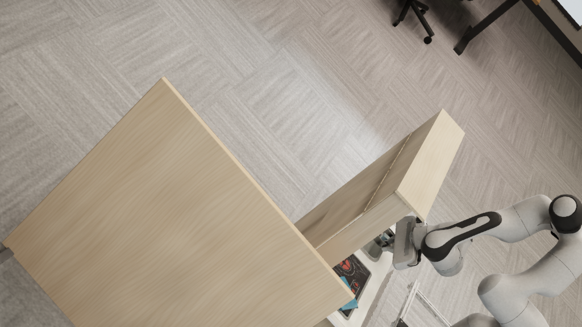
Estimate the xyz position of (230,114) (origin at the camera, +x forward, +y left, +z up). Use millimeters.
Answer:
(4079, 283, 230)

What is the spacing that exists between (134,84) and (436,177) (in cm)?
164.4

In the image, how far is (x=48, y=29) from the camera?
3522 mm

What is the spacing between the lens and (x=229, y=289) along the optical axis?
247.0 cm

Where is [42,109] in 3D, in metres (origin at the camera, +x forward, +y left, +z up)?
(3.231, 0.922, 0.199)

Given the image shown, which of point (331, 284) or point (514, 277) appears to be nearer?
point (331, 284)

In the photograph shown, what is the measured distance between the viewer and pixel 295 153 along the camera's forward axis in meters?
4.27

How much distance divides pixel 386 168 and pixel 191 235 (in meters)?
0.65

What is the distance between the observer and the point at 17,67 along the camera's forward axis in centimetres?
327.0

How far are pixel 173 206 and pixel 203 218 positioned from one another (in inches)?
3.77

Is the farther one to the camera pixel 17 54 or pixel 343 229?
pixel 17 54

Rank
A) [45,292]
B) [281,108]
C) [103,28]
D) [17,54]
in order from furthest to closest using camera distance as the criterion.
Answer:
[281,108]
[103,28]
[17,54]
[45,292]

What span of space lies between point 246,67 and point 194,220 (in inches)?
82.70

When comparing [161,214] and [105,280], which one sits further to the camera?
[105,280]

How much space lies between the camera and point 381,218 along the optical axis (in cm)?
238.3

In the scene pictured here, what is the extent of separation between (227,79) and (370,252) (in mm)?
1552

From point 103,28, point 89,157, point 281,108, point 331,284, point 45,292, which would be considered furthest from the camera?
point 281,108

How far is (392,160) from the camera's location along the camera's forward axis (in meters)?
2.74

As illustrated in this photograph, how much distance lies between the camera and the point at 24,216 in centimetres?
288.3

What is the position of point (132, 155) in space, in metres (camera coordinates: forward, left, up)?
(2.430, 0.443, 0.023)

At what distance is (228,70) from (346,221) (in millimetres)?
1981

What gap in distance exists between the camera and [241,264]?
2.42m

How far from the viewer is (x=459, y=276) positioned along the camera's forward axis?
470.4 cm
